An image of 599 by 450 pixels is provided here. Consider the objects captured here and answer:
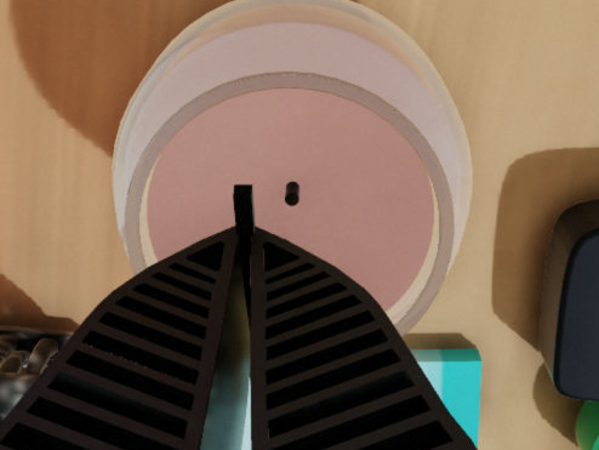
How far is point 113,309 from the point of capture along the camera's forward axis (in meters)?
0.106

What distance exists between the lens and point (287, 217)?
177 millimetres

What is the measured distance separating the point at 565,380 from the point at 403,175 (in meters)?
0.072

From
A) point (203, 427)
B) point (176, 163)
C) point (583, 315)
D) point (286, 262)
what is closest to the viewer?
point (203, 427)

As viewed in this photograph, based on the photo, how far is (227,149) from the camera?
6.75 inches

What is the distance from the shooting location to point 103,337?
0.103 m

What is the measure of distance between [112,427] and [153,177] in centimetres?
8.5

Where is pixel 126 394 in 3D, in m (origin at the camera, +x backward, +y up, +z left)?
(-0.096, -0.018, 0.018)

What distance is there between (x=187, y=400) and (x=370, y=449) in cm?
2.0

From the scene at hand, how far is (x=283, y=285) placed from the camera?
108mm

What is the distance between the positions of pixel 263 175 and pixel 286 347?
7.5 centimetres

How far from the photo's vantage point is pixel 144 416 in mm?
97

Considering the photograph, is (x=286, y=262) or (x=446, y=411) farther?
(x=286, y=262)

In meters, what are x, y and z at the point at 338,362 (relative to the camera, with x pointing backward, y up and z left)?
(-0.099, -0.015, -0.004)

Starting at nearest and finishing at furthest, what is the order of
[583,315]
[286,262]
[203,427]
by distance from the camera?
1. [203,427]
2. [286,262]
3. [583,315]

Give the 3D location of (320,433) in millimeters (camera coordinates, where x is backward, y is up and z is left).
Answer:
(-93, -21, -2)

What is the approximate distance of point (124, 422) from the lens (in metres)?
0.094

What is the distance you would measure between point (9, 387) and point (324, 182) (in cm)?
8.4

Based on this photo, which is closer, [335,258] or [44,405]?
[44,405]

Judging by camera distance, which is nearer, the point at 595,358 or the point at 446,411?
the point at 446,411

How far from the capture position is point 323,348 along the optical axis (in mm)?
101

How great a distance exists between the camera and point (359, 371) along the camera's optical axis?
0.331 feet
